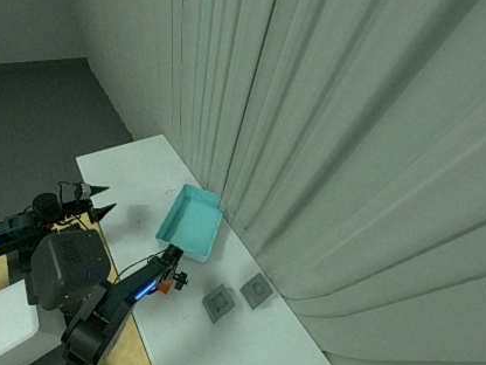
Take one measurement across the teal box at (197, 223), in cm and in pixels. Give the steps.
Physical size ≈ 26.5 cm
Edges: (167, 212), (217, 231)
Size in the image = sqrt((217 - 167)^2 + (231 - 212)^2) = 53 px
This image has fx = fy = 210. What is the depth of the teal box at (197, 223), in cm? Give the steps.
Distance from the camera = focal length * physical size / size in the image = 210 * 26.5 / 53 = 105.0 cm
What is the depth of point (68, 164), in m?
2.08
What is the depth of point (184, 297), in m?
0.86
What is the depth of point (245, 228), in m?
1.00
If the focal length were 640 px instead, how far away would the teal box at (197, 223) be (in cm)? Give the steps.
Distance from the camera = focal length * physical size / size in the image = 640 * 26.5 / 53 = 320.0 cm
